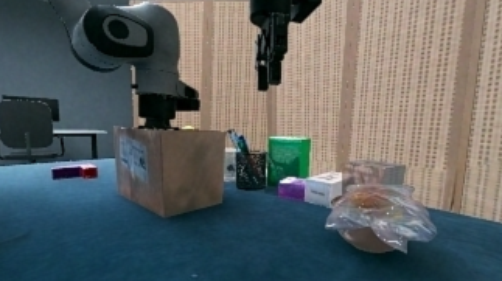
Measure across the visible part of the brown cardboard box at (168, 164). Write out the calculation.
True size ≈ 15.4 cm
Endpoints: (166, 217), (170, 129)
Size in pixels = √((170 − 166)² + (217 − 129)²) = 88 px
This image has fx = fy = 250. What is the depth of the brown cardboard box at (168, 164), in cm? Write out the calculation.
Distance from the camera = focal length × true size ÷ size in pixels = 250 × 15.4 ÷ 88 = 43.8 cm
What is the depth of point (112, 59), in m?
0.449
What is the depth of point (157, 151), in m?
0.421
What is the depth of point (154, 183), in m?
0.441
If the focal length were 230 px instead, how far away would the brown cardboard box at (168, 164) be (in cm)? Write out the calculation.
Distance from the camera = focal length × true size ÷ size in pixels = 230 × 15.4 ÷ 88 = 40.2 cm
